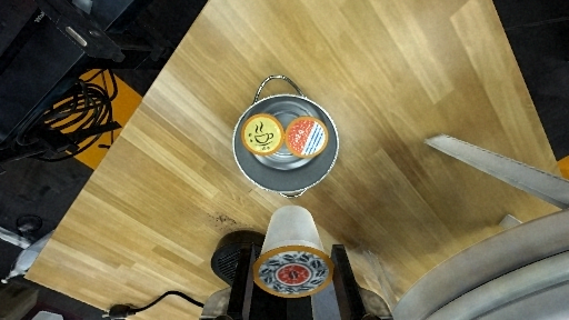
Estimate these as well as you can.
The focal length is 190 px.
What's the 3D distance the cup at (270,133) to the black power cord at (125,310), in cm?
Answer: 57.1
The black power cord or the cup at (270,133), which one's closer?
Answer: cup
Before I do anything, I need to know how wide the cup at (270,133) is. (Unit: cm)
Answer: 5.0
